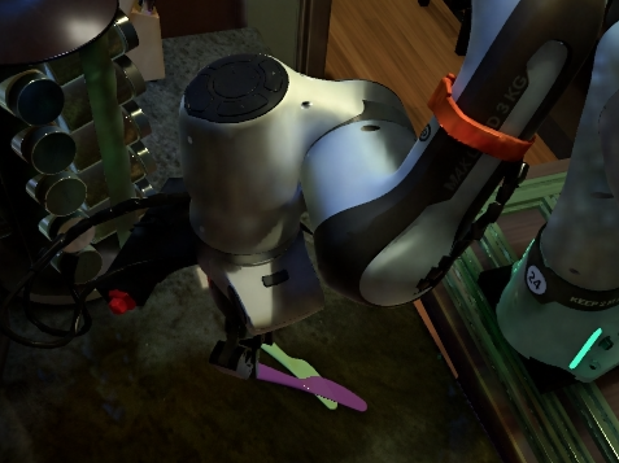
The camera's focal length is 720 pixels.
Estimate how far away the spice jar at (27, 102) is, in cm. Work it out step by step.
True size ≈ 4.4 cm
Edge pixels: (17, 118), (45, 75)
Size in pixels = √((45 - 17)² + (118 - 75)²) = 51 px
Distance from the camera = focal length × true size / size in pixels = 720 × 4.4 / 51 = 62.1 cm
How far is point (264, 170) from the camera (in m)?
0.49
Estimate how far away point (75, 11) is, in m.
0.64
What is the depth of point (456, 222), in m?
0.47
